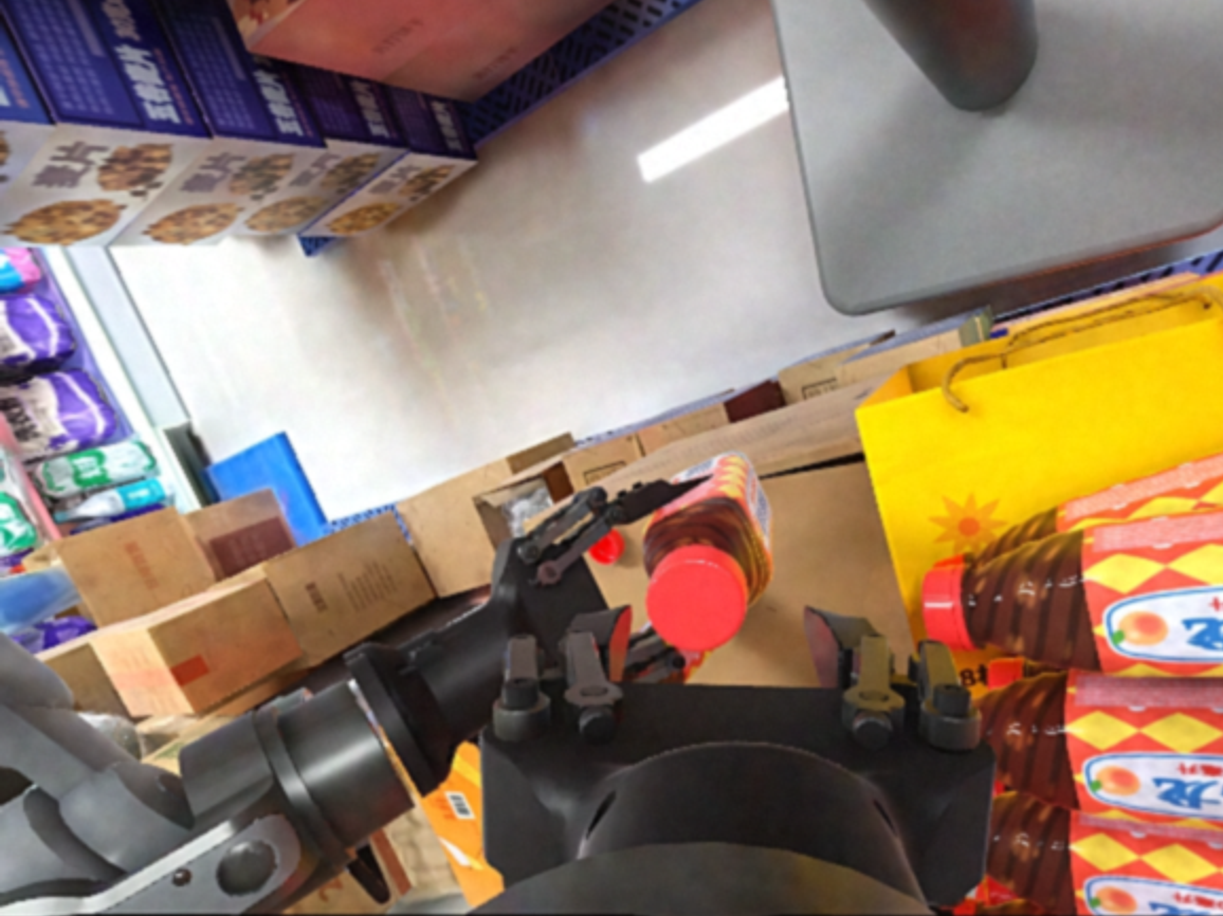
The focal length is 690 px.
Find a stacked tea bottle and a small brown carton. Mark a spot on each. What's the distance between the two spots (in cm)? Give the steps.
Stacked tea bottle: pixel (1198, 603), depth: about 24.8 cm
Small brown carton: pixel (149, 648), depth: about 131.1 cm
Offset across the image: about 120.1 cm
Depth offset = 131.1 - 24.8 = 106.3 cm
Distance = sqrt(offset across the image^2 + depth offset^2) = sqrt(120.1^2 + 106.3^2) = 160.4 cm
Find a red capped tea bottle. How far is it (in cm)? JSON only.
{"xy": [743, 529], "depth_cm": 30.4}
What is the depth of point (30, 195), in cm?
107.5
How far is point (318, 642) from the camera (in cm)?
154.3
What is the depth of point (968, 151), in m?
0.999
